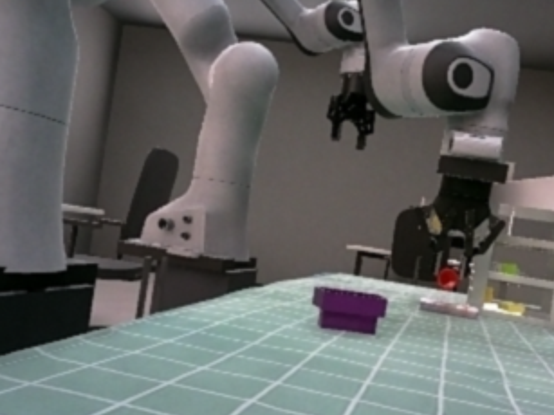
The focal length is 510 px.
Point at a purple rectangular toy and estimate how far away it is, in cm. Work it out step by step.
Position in the image: (354, 305)
Opposite edges: (315, 306), (384, 315)
Span in pixels = √((384 − 315)² + (315 − 306)²) = 70 px
True span ≈ 6.5 cm
Depth = focal length × true span ÷ span in pixels = 510 × 6.5 ÷ 70 = 47.4 cm
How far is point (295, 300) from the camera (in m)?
0.638
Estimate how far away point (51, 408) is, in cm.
21.3
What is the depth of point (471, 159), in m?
0.669
